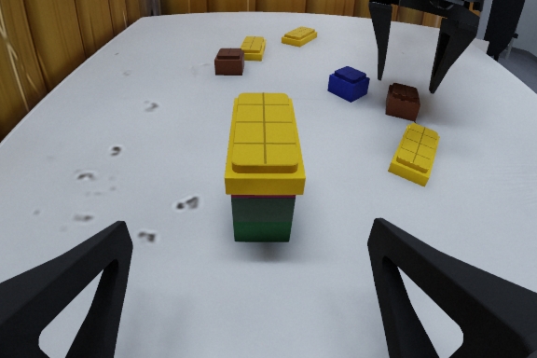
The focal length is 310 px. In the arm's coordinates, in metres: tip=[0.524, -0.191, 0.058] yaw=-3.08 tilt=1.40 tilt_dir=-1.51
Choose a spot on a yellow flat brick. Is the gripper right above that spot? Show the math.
Yellow flat brick: at (270, 162)
Spot straight below the gripper: (251, 298)
Gap right in the picture ≈ 0.008 m
Gap up in the picture ≈ 0.024 m
Picture right, in the arm's axes = (cos(yaw), sin(yaw)) = (cos(-3.08), sin(-3.08)) = (-0.998, -0.062)
Picture up, in the arm's axes = (-sin(yaw), cos(yaw)) = (0.062, -0.998)
Move = gap right · picture right + gap up · picture up = 0.008 · (-0.998, -0.062) + 0.024 · (0.062, -0.998) = (-0.006, -0.024) m
New position = tip + move = (0.524, -0.191) + (-0.006, -0.024) = (0.518, -0.215) m
Distance to move = √((-0.006)² + (-0.024)²) = 0.025 m
Lined up (within 0.02 m)? 0.025 ≥ 0.02, so no
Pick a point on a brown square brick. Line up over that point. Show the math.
Brown square brick: at (401, 107)
Spot straight below the gripper: (251, 298)
Gap right in the picture ≈ 0.147 m
Gap up in the picture ≈ 0.167 m
Picture right, in the arm's axes = (cos(yaw), sin(yaw)) = (cos(-3.08), sin(-3.08)) = (-0.998, -0.062)
Picture up, in the arm's axes = (-sin(yaw), cos(yaw)) = (0.062, -0.998)
Move = gap right · picture right + gap up · picture up = 0.147 · (-0.998, -0.062) + 0.167 · (0.062, -0.998) = (-0.136, -0.176) m
New position = tip + move = (0.524, -0.191) + (-0.136, -0.176) = (0.388, -0.367) m
Distance to move = √((-0.136)² + (-0.176)²) = 0.222 m
Lined up before moving (within 0.02 m)? 0.222 ≥ 0.02, so no
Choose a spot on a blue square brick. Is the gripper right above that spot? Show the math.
Blue square brick: at (348, 83)
Spot straight below the gripper: (251, 298)
Gap right in the picture ≈ 0.100 m
Gap up in the picture ≈ 0.200 m
Picture right, in the arm's axes = (cos(yaw), sin(yaw)) = (cos(-3.08), sin(-3.08)) = (-0.998, -0.062)
Picture up, in the arm's axes = (-sin(yaw), cos(yaw)) = (0.062, -0.998)
Move = gap right · picture right + gap up · picture up = 0.100 · (-0.998, -0.062) + 0.200 · (0.062, -0.998) = (-0.087, -0.206) m
New position = tip + move = (0.524, -0.191) + (-0.087, -0.206) = (0.437, -0.397) m
Distance to move = √((-0.087)² + (-0.206)²) = 0.224 m
Lined up (within 0.02 m)? 0.224 ≥ 0.02, so no
